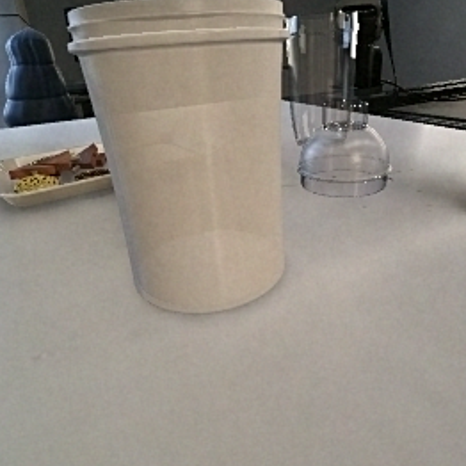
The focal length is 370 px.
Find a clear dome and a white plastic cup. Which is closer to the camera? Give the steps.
Clear dome: at (347, 162), depth ≈ 31.2 cm
White plastic cup: at (184, 153), depth ≈ 15.6 cm
Compare the depths: 15.6 < 31.2
Answer: white plastic cup
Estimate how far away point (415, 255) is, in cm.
23.1
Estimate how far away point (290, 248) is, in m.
0.25
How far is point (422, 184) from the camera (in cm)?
34.4
